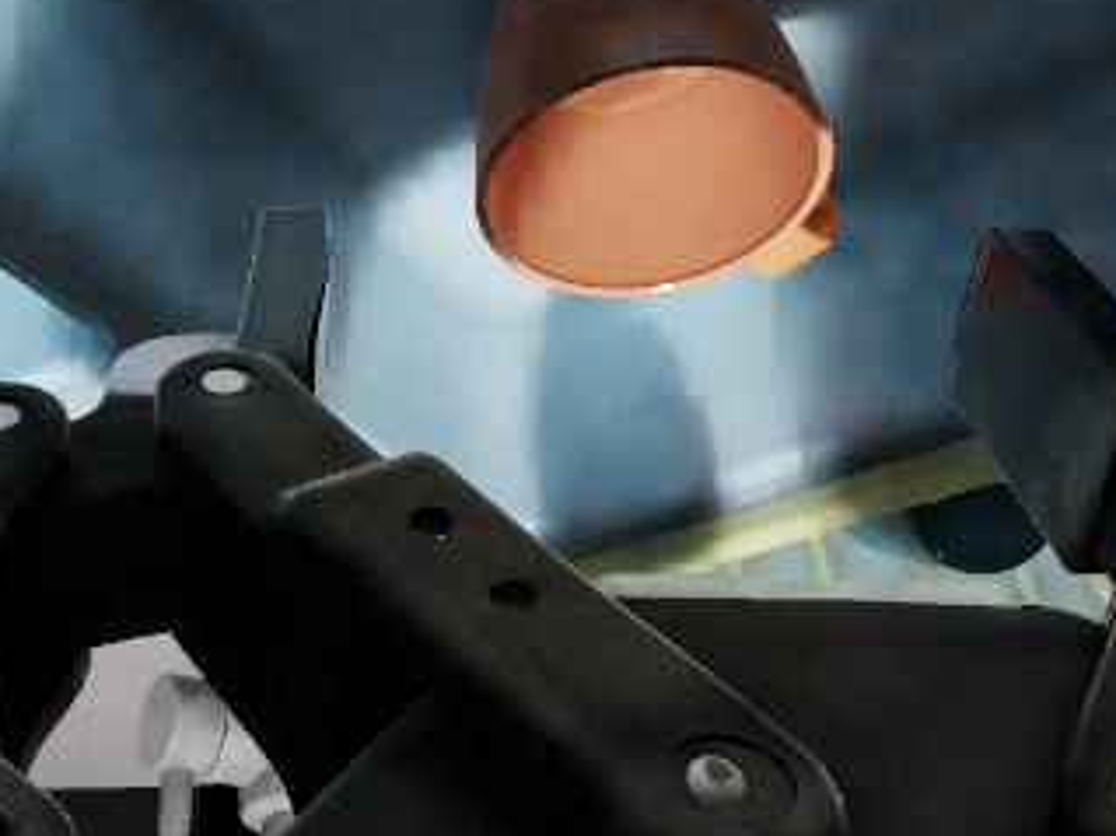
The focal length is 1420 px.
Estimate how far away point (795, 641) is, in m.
0.10
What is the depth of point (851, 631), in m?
0.10
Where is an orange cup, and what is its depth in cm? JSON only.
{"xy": [715, 169], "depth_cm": 26.0}
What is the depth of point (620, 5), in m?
0.22
